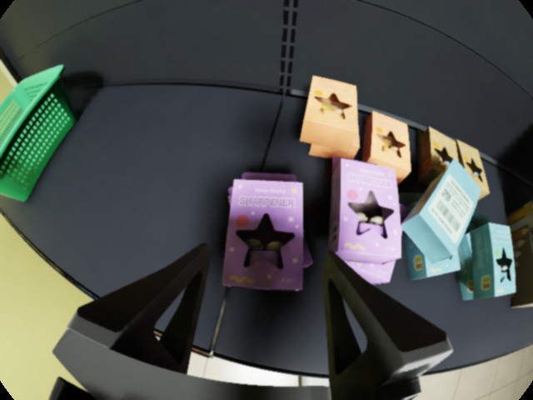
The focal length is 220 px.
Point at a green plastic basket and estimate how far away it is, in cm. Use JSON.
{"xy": [25, 147], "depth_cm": 18.9}
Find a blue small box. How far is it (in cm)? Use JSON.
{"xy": [485, 252], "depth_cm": 14.2}
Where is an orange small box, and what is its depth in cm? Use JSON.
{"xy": [331, 107], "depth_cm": 23.8}
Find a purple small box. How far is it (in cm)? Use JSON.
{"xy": [276, 244], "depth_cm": 14.5}
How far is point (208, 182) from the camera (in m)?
0.233
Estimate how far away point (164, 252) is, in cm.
20.1
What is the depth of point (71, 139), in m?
0.273
